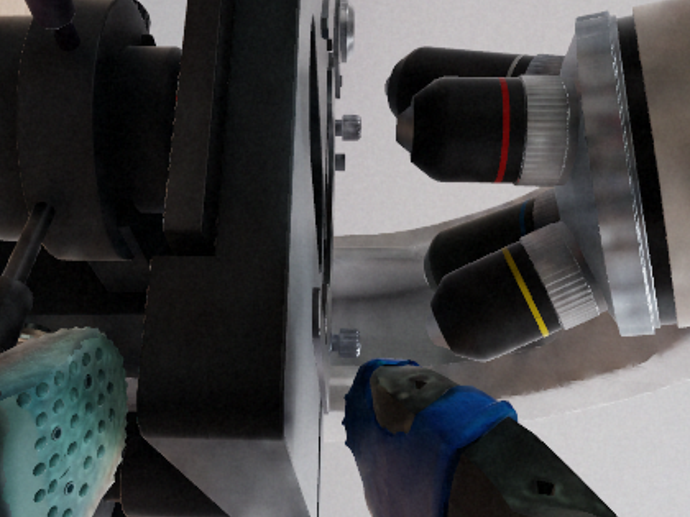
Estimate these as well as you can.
Is the tool tip left of pixel 28,238? Reply YES or NO. NO
Tell me whether pixel 28,238 is above or below the gripper axis in the wrist view, and how far. Answer in a sentence. The vertical component of pixel 28,238's offset from the gripper axis, in the wrist image, is 4 mm up.
Forward gap along the approach axis between gripper tips and pixel 28,238? Answer in a sentence. Along where the gripper points, the separation between its tips and pixel 28,238 is 33 mm.
